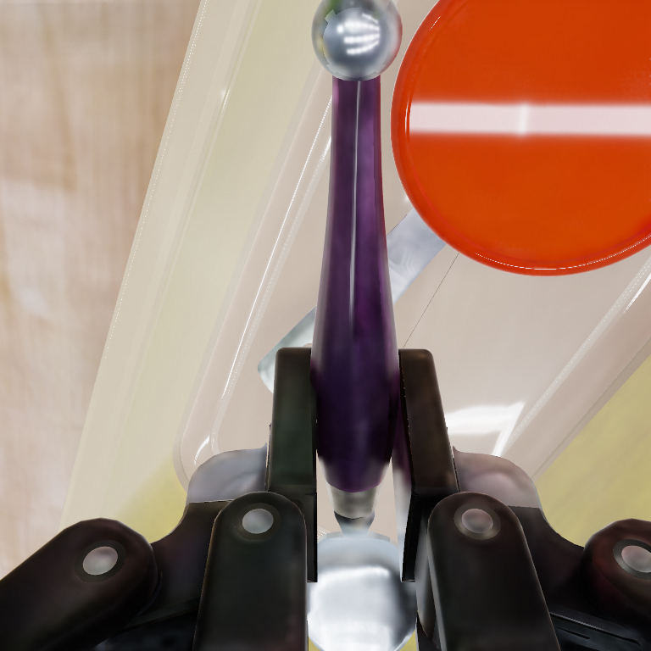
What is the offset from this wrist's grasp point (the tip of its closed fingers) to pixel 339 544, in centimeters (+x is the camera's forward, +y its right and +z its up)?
(3.5, -0.2, -4.3)

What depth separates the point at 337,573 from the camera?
0.167 metres

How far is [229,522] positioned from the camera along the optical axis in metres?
0.079

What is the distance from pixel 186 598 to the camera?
0.076 m

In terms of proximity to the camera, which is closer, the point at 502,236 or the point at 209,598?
the point at 209,598

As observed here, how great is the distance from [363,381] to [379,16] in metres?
0.053

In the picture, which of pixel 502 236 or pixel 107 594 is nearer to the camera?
pixel 107 594

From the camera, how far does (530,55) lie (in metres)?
0.108

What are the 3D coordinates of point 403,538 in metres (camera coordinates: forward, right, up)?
(0.095, 0.012, -0.032)

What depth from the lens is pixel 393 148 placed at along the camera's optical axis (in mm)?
122

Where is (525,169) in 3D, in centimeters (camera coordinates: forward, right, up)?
(11.7, 3.7, 2.9)

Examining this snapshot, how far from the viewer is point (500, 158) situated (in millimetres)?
117

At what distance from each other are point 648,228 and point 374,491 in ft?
0.233

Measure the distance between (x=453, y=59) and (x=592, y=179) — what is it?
0.033m

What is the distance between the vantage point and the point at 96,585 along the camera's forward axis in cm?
7.1

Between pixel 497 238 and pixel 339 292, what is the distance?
4.8 cm

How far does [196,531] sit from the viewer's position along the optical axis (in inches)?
3.34

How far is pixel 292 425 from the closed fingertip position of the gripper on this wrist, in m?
0.028

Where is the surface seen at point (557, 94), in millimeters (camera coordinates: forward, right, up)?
(109, 41, 40)

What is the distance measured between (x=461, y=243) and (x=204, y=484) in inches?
2.73

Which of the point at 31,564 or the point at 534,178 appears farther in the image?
the point at 534,178

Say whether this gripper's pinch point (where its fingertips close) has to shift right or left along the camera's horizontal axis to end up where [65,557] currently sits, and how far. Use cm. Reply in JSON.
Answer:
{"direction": "left", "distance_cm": 3.6}

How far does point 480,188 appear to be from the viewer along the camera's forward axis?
0.121m

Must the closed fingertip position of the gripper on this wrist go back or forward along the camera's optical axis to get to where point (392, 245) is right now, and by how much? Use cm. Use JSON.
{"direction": "forward", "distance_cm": 3.8}

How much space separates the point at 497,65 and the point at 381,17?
51 mm
